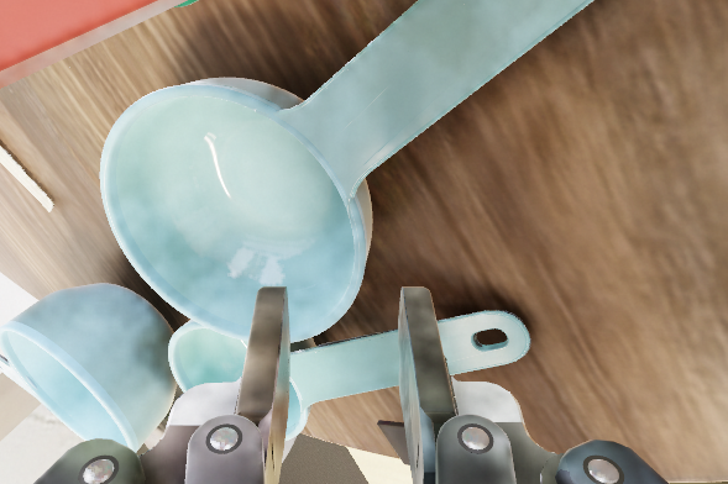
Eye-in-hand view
Does the hand's line of travel pass the large teal measuring cup located at <275, 212> at a distance of 0.5 inches or less? Answer: no
distance left right from fingers to the teal container located at <80, 357>? Tell me briefly. Answer: I'd say 4.5 inches left.
how far is point <365, 314> off the gripper centerline, left or right? Tell me briefly. Answer: Approximately 0.4 inches right.
Q: how far are the fingertips from point <571, 88>? Tell me briefly. Answer: 2.9 inches in a straight line.
Give the depth of the teal container located at <80, 357> relative to the camera. Tell me briefly. Answer: Roughly 10.3 inches from the viewpoint.
